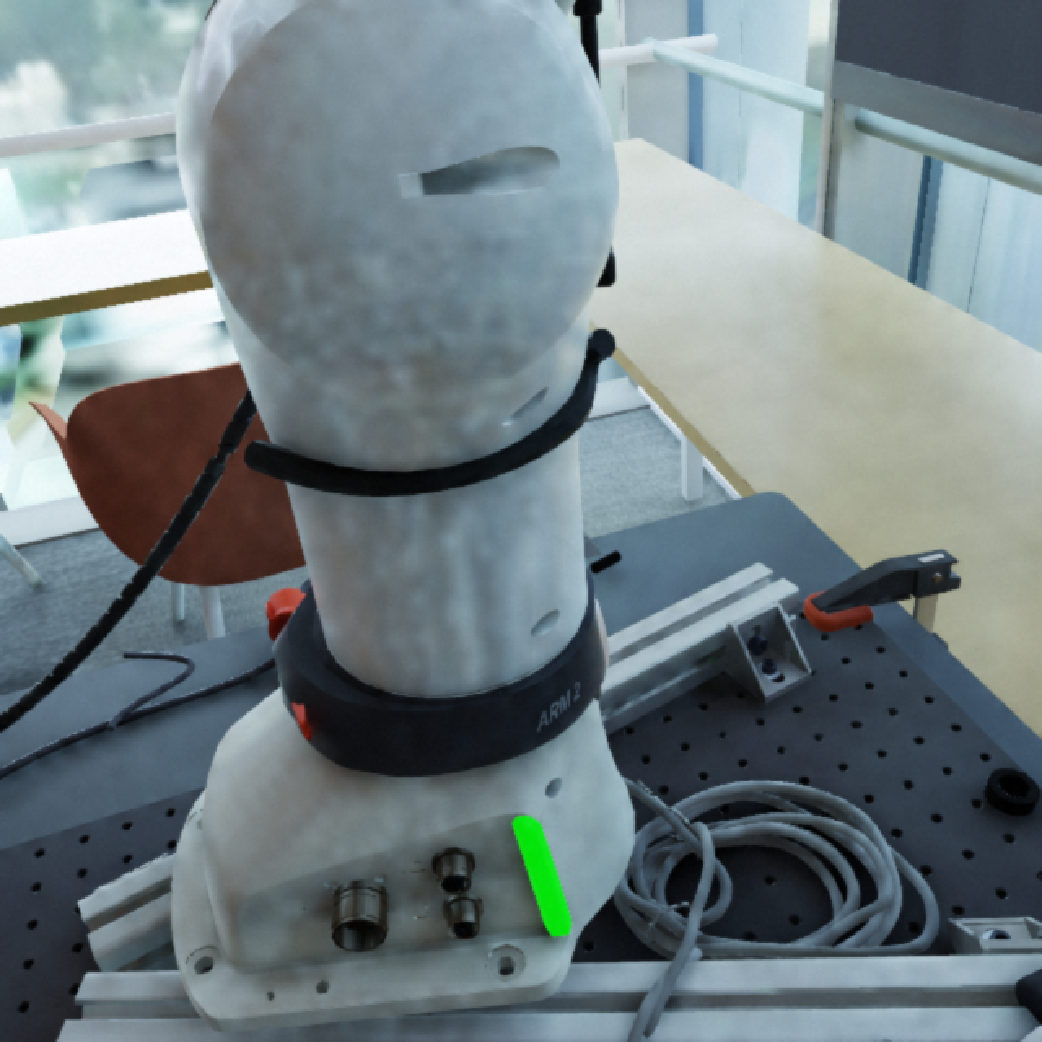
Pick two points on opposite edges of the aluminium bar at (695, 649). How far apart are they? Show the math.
Physical size ~ 5.3 cm
Endpoints: (671, 605), (711, 678)
Size in the image = sqrt((711 - 671)**2 + (678 - 605)**2) = 83 px
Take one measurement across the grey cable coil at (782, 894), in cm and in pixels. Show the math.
Physical size ~ 15.3 cm
Endpoints: (618, 910), (924, 882)
Size in the image = sqrt((924 - 618)**2 + (910 - 882)**2) = 307 px
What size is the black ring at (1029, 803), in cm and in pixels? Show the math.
Physical size ~ 2.6 cm
Endpoints: (1001, 812), (1021, 771)
Size in the image = sqrt((1021 - 1001)**2 + (812 - 771)**2) = 46 px
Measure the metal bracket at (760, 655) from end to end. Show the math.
Physical size ~ 5.3 cm
Endpoints: (742, 617), (780, 695)
Size in the image = sqrt((780 - 742)**2 + (695 - 617)**2) = 87 px
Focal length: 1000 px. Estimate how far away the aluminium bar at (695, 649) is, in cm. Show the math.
Distance from the camera = focal length * physical size / size in the image = 1000 * 5.3 / 83 = 63.9 cm
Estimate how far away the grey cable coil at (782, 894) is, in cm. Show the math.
Distance from the camera = focal length * physical size / size in the image = 1000 * 15.3 / 307 = 49.8 cm
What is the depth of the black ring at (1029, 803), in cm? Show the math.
Distance from the camera = focal length * physical size / size in the image = 1000 * 2.6 / 46 = 56.5 cm
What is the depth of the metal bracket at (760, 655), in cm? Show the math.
Distance from the camera = focal length * physical size / size in the image = 1000 * 5.3 / 87 = 60.9 cm
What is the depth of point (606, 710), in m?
0.616
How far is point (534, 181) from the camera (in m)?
0.208
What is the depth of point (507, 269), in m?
0.212
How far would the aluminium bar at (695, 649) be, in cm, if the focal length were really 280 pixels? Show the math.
Distance from the camera = focal length * physical size / size in the image = 280 * 5.3 / 83 = 17.9 cm
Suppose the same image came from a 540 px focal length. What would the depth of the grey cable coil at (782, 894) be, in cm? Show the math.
Distance from the camera = focal length * physical size / size in the image = 540 * 15.3 / 307 = 26.9 cm
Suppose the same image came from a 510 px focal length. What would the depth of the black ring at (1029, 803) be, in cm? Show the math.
Distance from the camera = focal length * physical size / size in the image = 510 * 2.6 / 46 = 28.8 cm
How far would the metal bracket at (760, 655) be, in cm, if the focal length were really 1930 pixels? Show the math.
Distance from the camera = focal length * physical size / size in the image = 1930 * 5.3 / 87 = 117.6 cm
